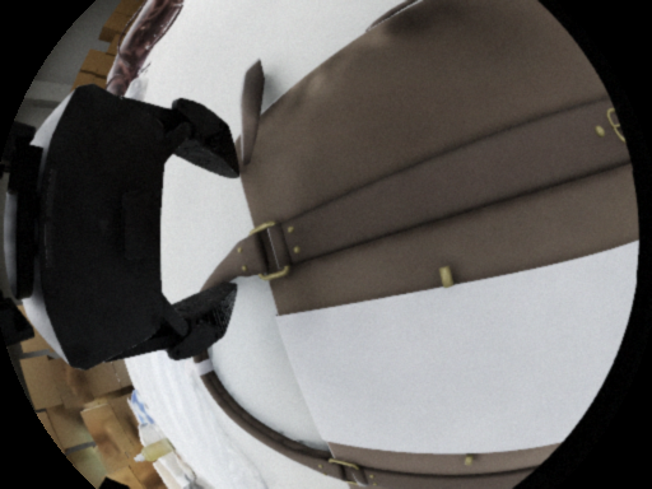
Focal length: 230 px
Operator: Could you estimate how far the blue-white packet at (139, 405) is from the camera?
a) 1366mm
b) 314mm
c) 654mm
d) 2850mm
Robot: c
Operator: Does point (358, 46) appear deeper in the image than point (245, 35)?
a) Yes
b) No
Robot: b
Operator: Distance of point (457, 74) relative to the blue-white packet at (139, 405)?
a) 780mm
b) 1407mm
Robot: b
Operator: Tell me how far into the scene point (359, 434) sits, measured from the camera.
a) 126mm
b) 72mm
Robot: a
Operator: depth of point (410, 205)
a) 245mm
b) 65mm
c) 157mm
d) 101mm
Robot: d
